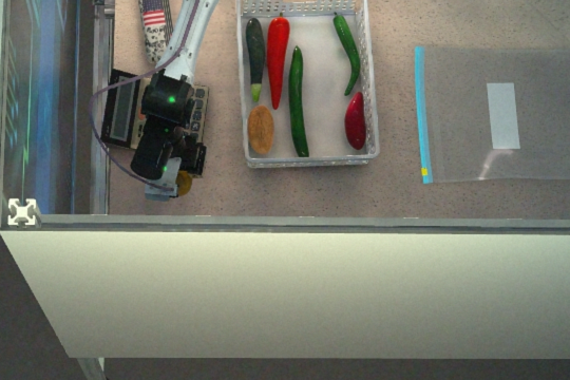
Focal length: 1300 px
(1) Before the grasp: does the brown potato fit within a 0.076 m grip aperture?
Solution: Yep.
(2) Give me the longest visible dimension of the brown potato.
Solution: 0.09 m.
(3) How far off is the dark eggplant at (257,51) from whoever took this picture?
Solution: 2.49 m.
